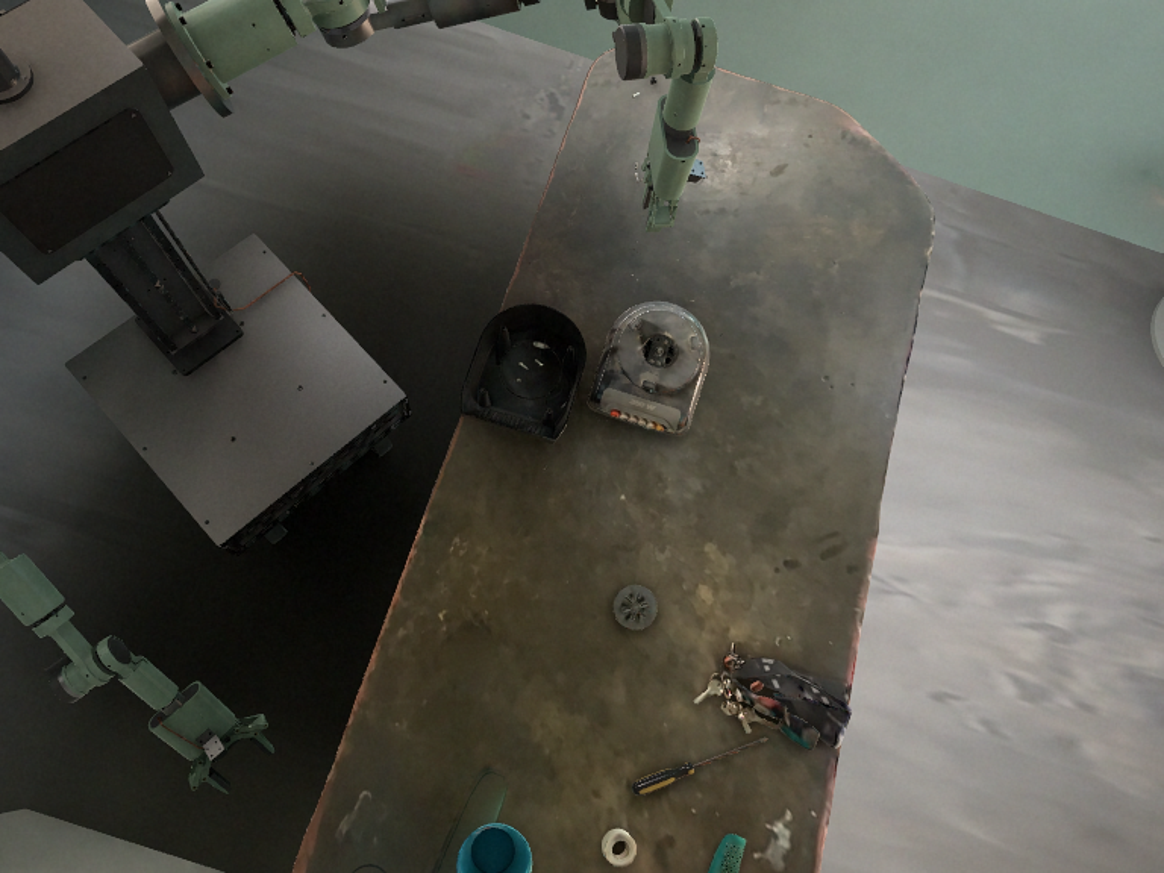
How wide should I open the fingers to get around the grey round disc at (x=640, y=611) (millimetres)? Roughly 59mm.
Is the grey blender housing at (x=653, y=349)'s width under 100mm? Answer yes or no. no
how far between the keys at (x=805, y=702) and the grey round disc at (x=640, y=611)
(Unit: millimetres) I get 241mm.
